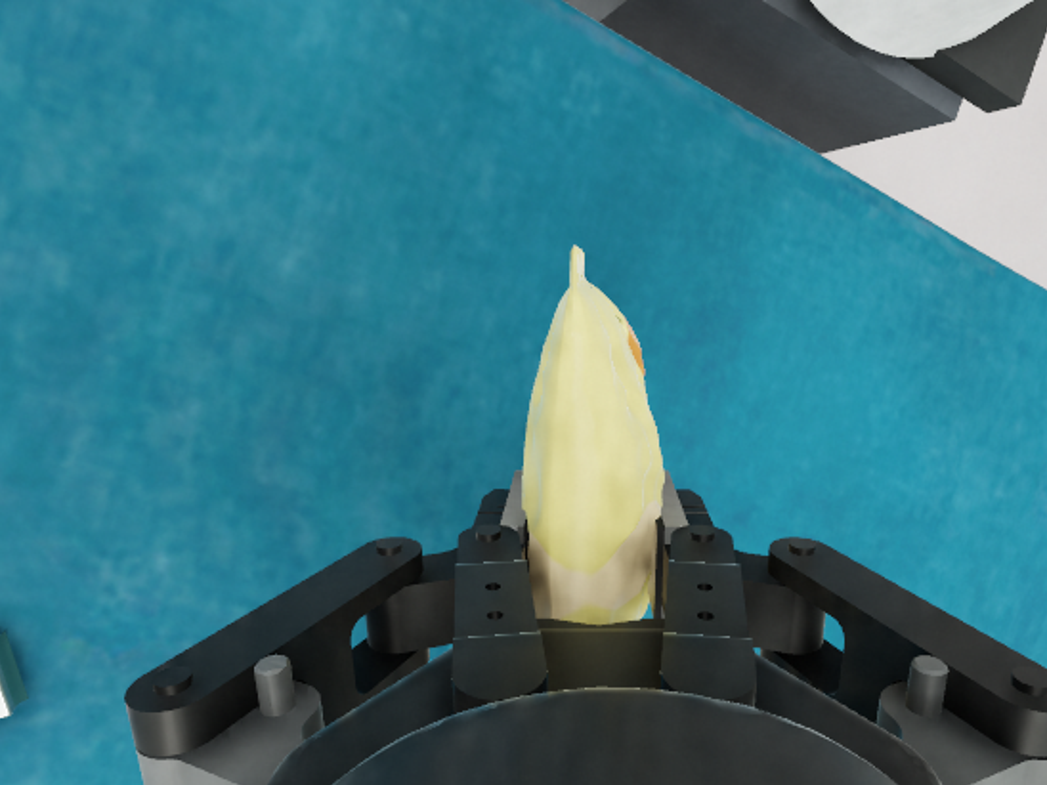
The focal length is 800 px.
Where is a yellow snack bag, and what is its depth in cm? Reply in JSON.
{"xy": [585, 411], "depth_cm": 14.3}
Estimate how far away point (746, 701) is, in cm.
9.7
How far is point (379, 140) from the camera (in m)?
0.26
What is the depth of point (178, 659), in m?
0.12
